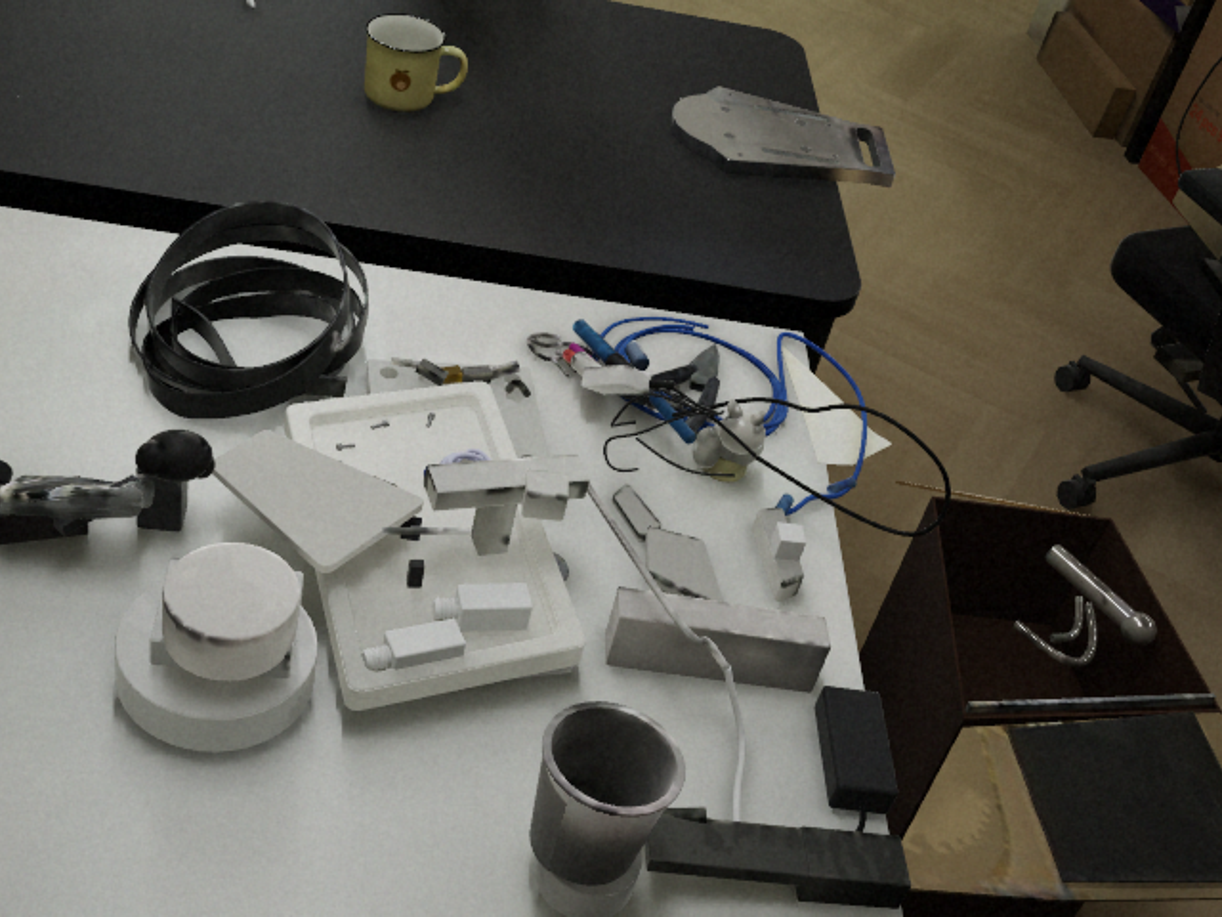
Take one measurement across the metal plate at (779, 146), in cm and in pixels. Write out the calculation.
Physical size ≈ 29.4 cm
Edge pixels: (670, 116), (895, 173)
Apparent size = √((895 - 670)² + (173 - 116)²) = 232 px
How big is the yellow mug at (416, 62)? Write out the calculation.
Physical size ≈ 12.3 cm
Edge pixels: (366, 62), (467, 62)
Apparent size = 467 - 366 = 101 px
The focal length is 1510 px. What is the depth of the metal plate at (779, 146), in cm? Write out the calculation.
Distance from the camera = focal length × physical size / apparent size = 1510 × 29.4 / 232 = 191.4 cm
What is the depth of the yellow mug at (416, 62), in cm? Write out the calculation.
Distance from the camera = focal length × physical size / apparent size = 1510 × 12.3 / 101 = 183.9 cm
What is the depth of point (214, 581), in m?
1.105
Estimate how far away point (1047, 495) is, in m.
2.723
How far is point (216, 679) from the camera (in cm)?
109.4
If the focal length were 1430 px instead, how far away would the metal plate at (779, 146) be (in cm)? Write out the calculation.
Distance from the camera = focal length × physical size / apparent size = 1430 × 29.4 / 232 = 181.2 cm
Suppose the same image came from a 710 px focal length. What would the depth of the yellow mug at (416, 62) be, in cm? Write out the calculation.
Distance from the camera = focal length × physical size / apparent size = 710 × 12.3 / 101 = 86.5 cm
